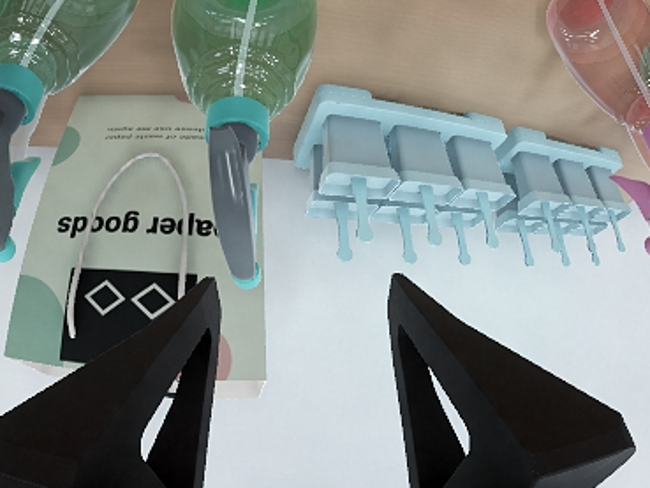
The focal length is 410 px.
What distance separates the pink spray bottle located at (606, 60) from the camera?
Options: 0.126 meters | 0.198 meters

0.198 meters

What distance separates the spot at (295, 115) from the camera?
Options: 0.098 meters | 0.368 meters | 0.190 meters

0.368 meters

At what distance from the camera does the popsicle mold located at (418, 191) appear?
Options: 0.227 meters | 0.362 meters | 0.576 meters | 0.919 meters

0.362 meters

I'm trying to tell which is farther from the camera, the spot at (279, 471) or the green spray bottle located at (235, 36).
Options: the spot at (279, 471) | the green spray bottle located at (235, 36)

the spot at (279, 471)

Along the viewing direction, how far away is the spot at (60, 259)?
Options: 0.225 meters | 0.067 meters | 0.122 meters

0.225 meters

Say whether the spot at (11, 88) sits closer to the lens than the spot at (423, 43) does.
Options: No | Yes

Yes

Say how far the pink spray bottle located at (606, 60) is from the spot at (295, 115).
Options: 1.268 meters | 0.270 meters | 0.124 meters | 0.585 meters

0.270 meters

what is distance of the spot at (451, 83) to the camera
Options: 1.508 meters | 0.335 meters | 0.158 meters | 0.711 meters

0.335 meters

